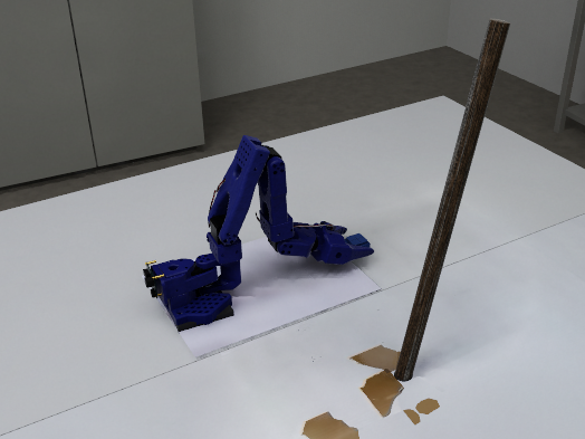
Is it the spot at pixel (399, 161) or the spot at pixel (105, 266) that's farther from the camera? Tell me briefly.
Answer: Looks like the spot at pixel (399, 161).
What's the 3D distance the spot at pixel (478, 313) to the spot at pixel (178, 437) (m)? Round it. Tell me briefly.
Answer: Just about 0.5 m.
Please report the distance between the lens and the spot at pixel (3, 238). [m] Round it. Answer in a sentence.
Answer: It's 1.2 m away.
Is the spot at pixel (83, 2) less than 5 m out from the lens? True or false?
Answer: True
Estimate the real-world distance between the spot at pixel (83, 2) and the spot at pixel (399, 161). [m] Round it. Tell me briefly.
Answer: roughly 1.6 m
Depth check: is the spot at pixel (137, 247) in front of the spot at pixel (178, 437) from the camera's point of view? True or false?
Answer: False
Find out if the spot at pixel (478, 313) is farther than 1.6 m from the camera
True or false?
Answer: False
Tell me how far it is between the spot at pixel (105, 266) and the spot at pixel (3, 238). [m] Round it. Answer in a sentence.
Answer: They're about 0.2 m apart.
